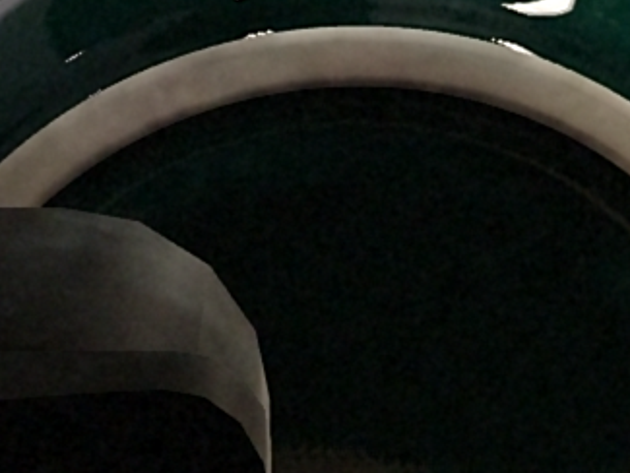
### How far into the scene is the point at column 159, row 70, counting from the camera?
0.078 m

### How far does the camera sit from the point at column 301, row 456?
0.090 m

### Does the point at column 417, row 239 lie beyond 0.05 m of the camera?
yes

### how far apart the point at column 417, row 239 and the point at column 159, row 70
0.021 m

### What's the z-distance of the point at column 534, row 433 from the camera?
0.091 m

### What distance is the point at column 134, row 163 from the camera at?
0.082 m

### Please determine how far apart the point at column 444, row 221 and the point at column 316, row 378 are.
0.014 m

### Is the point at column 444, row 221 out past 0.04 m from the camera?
yes

